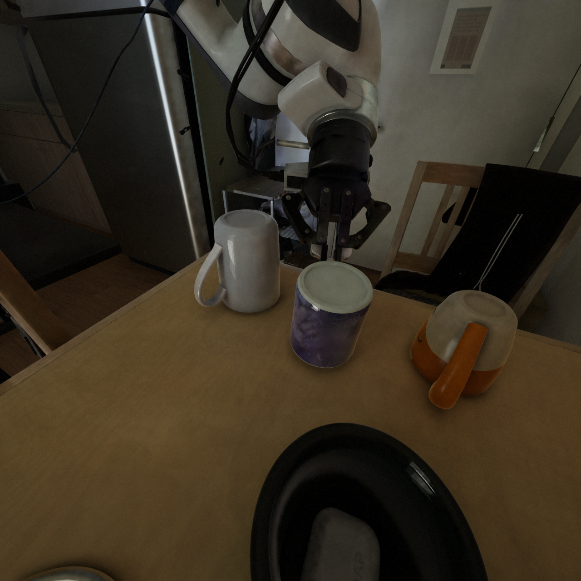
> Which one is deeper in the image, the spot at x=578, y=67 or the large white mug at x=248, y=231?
spot at x=578, y=67
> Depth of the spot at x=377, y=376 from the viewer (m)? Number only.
0.292
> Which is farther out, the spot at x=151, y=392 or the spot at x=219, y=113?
spot at x=219, y=113
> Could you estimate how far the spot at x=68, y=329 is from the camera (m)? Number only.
1.358
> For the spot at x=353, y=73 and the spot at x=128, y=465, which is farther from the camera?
spot at x=353, y=73
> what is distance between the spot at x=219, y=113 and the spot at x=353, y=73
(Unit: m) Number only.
1.187
